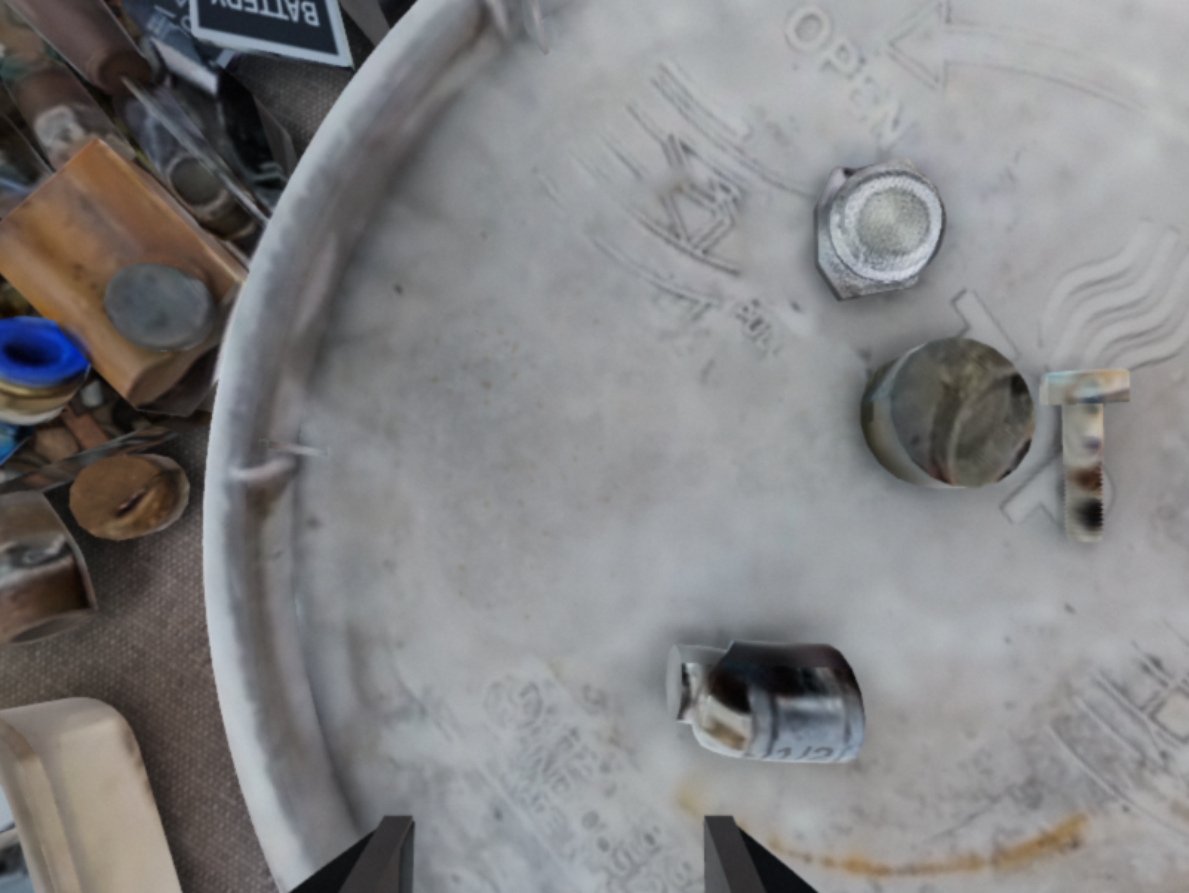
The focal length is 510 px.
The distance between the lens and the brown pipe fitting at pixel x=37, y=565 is 6.0 inches.
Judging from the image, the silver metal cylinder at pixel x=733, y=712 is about 2.0 inches long.
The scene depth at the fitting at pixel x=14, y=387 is 5.2 inches.
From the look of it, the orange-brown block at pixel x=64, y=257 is 5.6 inches from the camera.
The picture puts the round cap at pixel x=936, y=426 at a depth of 5.7 inches.
